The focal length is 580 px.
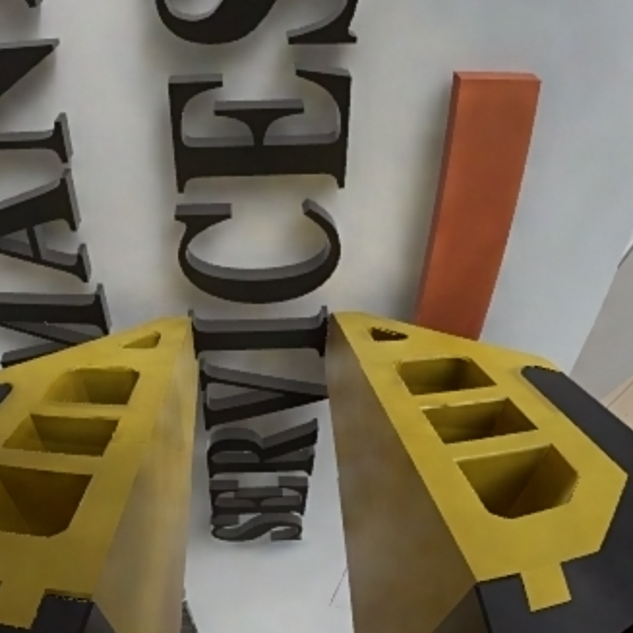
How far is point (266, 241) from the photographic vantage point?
0.09 metres

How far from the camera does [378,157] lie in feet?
0.26

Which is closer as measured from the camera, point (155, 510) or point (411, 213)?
point (155, 510)

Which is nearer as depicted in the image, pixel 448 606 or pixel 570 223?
pixel 448 606

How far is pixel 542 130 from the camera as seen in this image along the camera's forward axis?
78mm

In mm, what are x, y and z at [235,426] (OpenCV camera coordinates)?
(-16, 23, 117)

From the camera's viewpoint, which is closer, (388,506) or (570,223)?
(388,506)

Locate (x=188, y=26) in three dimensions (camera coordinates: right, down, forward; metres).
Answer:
(-0.014, -0.033, 0.059)

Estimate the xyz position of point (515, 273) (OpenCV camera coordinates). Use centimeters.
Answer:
(3.5, -0.6, 9.7)

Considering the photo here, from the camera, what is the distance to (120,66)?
0.208 feet

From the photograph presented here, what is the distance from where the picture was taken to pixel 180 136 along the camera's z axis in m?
0.07

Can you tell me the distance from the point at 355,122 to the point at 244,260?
0.089ft

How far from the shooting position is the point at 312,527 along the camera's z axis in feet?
0.51

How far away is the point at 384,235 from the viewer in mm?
87

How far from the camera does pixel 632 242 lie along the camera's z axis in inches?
6.00

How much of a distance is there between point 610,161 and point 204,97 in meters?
0.07

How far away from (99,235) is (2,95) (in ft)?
0.08

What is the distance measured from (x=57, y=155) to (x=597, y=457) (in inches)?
2.98

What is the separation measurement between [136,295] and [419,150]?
0.05 metres

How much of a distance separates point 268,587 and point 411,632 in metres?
0.15

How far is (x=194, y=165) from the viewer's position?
72 millimetres
